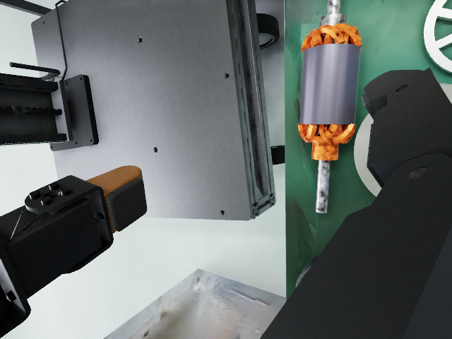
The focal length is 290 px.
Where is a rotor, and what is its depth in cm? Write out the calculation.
Position in the image: (335, 80)
Opposite edges: (301, 104), (355, 108)
Size in the image = √((355 - 301)² + (108 - 104)²) = 54 px
Actual size ≈ 4.3 cm
Distance from the camera = focal length × actual size / size in the image = 290 × 4.3 / 54 = 23.1 cm
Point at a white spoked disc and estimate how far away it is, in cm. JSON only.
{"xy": [438, 6], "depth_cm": 21.6}
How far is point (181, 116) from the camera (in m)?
0.58
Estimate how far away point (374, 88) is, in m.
0.12
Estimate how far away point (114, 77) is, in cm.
66.3
